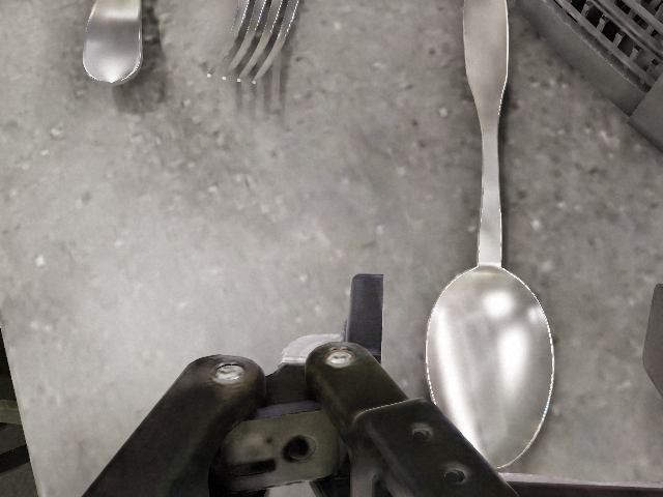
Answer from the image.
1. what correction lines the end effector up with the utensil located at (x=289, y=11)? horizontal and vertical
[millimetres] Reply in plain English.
Pointing the fingers straight at the utensil located at (x=289, y=11) calls for a shift of 68 millimetres to the left and 60 millimetres up.
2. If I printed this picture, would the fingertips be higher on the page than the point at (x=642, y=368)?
Yep.
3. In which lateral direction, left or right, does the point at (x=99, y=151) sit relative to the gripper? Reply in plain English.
With respect to the fingers, the point at (x=99, y=151) is located on the left.
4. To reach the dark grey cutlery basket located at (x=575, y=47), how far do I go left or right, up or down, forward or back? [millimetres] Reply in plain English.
In the tool frame, the dark grey cutlery basket located at (x=575, y=47) is offset from the fingertips by 32 millimetres to the right, 50 millimetres up and 100 millimetres forward.
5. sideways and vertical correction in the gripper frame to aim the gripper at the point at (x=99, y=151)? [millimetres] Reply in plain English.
In the gripper's frame, pointing the fingers straight at the point at (x=99, y=151) calls for a shift of 132 millimetres to the left and 14 millimetres up.
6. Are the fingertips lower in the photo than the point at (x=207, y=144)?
Yep.
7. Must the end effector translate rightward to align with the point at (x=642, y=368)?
yep
